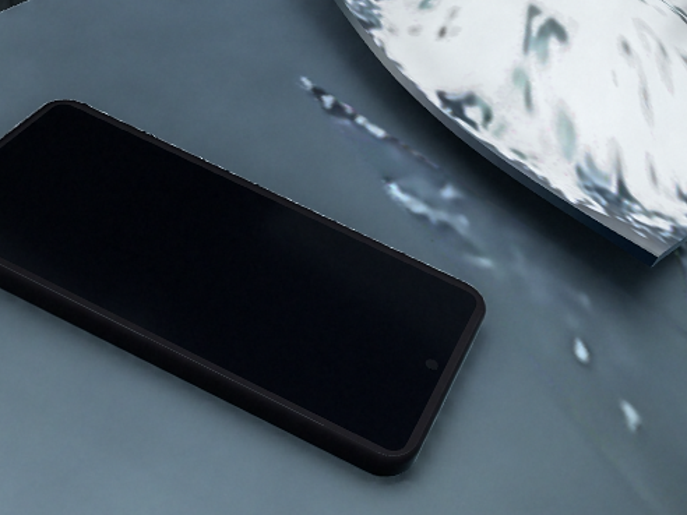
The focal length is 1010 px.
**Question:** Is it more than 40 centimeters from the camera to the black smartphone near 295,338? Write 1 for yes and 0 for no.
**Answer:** 0

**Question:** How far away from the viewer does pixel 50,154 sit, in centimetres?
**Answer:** 32.1 centimeters

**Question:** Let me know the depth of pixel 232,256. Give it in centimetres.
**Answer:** 30.6 centimeters

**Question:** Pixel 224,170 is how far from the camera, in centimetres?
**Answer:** 33.2 centimeters

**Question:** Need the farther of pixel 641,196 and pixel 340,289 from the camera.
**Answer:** Pixel 641,196

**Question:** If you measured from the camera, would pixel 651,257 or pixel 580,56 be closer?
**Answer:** Pixel 651,257

